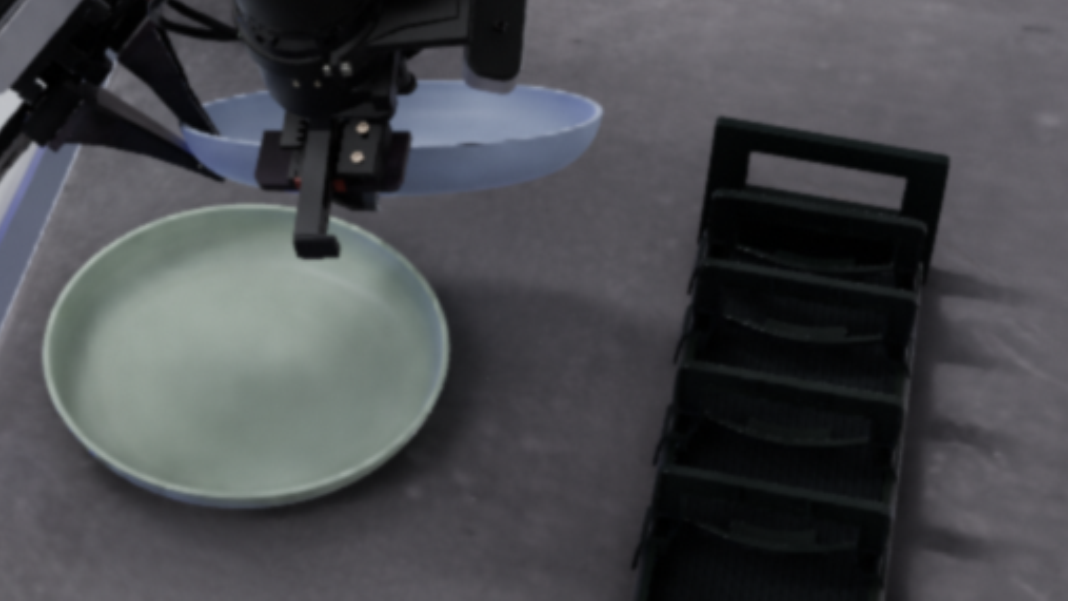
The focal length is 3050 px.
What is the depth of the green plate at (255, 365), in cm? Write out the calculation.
Actual size ≈ 19.8 cm
Edges: (42, 356), (448, 356)
Apparent size = 448 - 42 = 406 px
Depth = focal length * actual size / apparent size = 3050 * 19.8 / 406 = 148.7 cm
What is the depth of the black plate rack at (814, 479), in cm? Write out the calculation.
Actual size ≈ 11.3 cm
Edges: (674, 357), (907, 396)
Apparent size = sqrt((907 - 674)^2 + (396 - 357)^2) = 236 px
Depth = focal length * actual size / apparent size = 3050 * 11.3 / 236 = 146.0 cm
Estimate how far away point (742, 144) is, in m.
1.529
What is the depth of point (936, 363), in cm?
150.9
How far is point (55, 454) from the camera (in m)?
1.459
